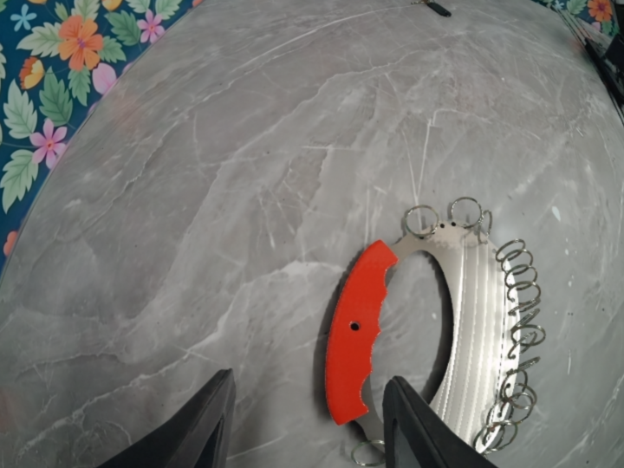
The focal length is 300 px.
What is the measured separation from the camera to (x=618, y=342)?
0.486 ft

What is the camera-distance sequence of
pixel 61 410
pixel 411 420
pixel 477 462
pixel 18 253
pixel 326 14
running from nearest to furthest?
1. pixel 477 462
2. pixel 411 420
3. pixel 61 410
4. pixel 18 253
5. pixel 326 14

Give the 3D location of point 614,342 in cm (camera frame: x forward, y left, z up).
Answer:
(14.9, -26.0, -9.4)

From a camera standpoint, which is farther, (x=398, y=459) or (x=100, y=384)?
(x=100, y=384)

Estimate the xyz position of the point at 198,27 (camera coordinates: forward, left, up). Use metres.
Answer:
(0.341, 0.166, 0.300)

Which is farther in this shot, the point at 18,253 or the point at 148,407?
the point at 18,253

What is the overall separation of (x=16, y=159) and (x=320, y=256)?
0.367 meters

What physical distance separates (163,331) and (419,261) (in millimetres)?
180

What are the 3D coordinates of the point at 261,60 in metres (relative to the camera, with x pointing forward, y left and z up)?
(0.286, 0.056, 0.190)

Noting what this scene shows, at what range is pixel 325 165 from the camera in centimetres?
22.4

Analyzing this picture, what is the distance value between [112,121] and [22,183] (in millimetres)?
143

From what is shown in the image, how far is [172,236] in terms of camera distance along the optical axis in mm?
207

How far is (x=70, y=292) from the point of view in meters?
0.192

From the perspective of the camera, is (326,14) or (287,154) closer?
(287,154)

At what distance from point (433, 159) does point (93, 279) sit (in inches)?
11.57

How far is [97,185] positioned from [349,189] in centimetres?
23.4

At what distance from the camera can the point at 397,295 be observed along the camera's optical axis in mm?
183

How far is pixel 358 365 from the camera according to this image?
0.156m

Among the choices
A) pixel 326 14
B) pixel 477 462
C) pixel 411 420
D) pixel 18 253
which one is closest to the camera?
pixel 477 462

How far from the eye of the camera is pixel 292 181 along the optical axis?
22.0 centimetres

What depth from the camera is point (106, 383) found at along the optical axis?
16.3 centimetres

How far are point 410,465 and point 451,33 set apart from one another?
444 mm

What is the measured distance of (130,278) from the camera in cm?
19.5
